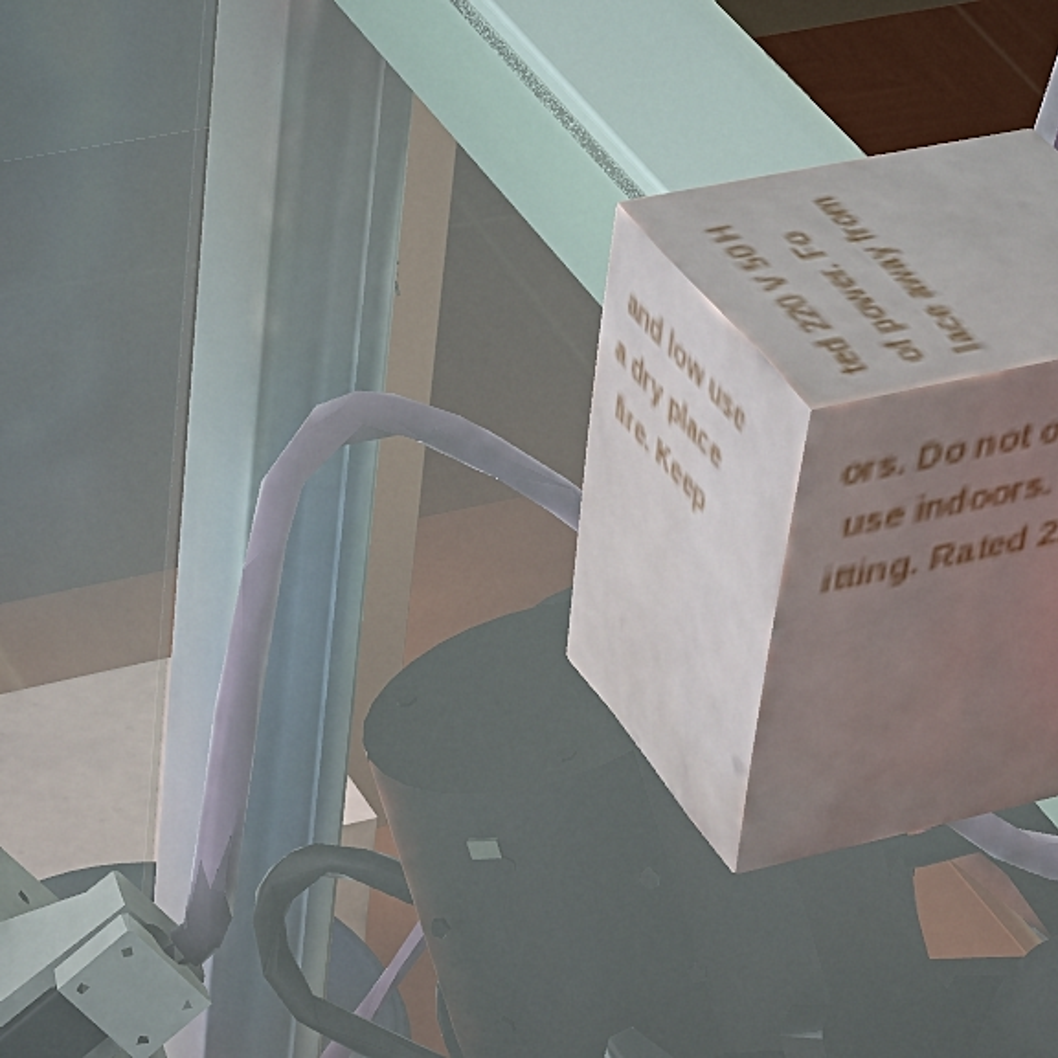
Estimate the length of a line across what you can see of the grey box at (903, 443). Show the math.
Real size ~ 8.7 cm
Edges: (862, 842), (934, 145)
Apparent size = sqrt((934 - 862)**2 + (842 - 145)**2) = 701 px
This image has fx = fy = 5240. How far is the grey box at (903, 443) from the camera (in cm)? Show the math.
Depth = focal length * real size / apparent size = 5240 * 8.7 / 701 = 65.0 cm
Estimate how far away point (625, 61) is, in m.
0.80
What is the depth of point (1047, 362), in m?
0.62
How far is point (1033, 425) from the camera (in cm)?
62.3
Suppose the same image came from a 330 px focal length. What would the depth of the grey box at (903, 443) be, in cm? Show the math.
Depth = focal length * real size / apparent size = 330 * 8.7 / 701 = 4.1 cm
